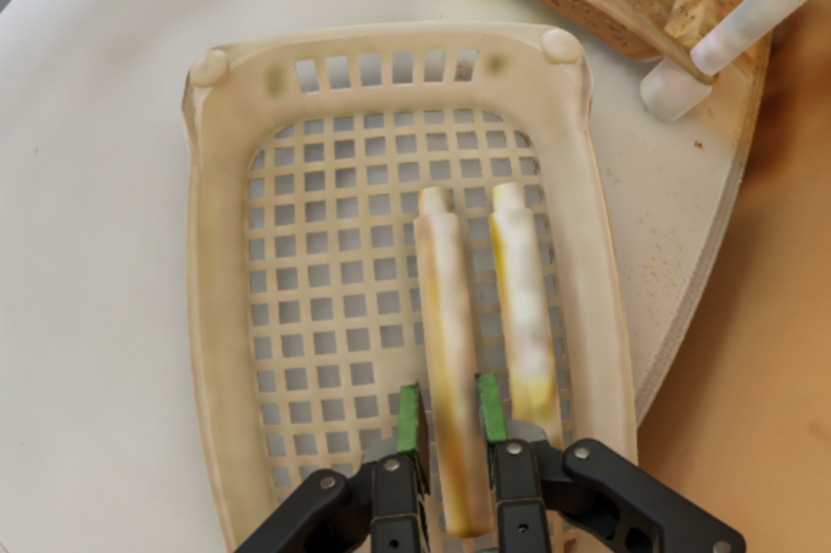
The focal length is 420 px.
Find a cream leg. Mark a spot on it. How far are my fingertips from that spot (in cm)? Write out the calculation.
Where the fingertips would meet: pixel (450, 401), depth: about 15.8 cm
Cream leg: pixel (455, 336), depth: about 15.9 cm
Forward = object depth - fingertip depth = 15.9 - 15.8 = 0.1 cm
Right of the fingertips: about 0.2 cm
Down from the fingertips: about -2.5 cm
Distance = sqrt(forward^2 + right^2 + down^2) = sqrt(0.1^2 + 0.2^2 + (-2.5)^2) = 2.5 cm
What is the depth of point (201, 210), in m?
0.150
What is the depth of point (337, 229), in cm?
17.8
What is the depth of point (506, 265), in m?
0.168
